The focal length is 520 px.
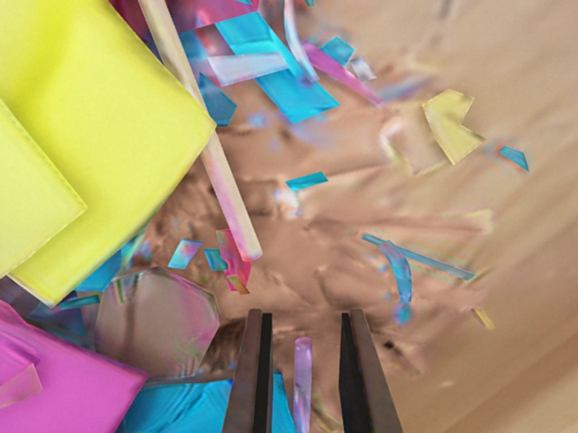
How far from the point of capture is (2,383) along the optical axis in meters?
0.15

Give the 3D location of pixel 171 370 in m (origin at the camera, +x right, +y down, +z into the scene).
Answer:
(-0.039, 0.052, 0.175)

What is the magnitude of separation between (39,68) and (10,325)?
73 mm

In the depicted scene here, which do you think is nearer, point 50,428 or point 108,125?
point 108,125

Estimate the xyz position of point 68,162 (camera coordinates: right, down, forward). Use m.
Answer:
(-0.053, -0.013, 0.126)

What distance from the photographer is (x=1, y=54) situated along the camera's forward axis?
11.3cm

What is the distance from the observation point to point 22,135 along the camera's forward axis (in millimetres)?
113

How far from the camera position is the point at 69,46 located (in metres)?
0.12

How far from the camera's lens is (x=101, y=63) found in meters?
0.12

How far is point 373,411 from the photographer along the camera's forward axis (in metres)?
0.12

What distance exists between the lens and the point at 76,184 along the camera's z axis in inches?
5.04

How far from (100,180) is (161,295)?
50mm

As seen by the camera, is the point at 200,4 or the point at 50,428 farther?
the point at 50,428

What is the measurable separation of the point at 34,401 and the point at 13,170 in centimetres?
7.6

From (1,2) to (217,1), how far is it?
0.159 ft

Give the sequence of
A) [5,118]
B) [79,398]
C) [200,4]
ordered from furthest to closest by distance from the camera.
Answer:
[79,398]
[200,4]
[5,118]

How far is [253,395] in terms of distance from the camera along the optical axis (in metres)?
0.12

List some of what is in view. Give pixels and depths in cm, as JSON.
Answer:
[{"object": "yellow paper scrap", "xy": [445, 105], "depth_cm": 14.5}, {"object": "long cream stick", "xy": [250, 245], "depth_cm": 13.1}, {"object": "light purple stick", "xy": [302, 365], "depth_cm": 17.2}]
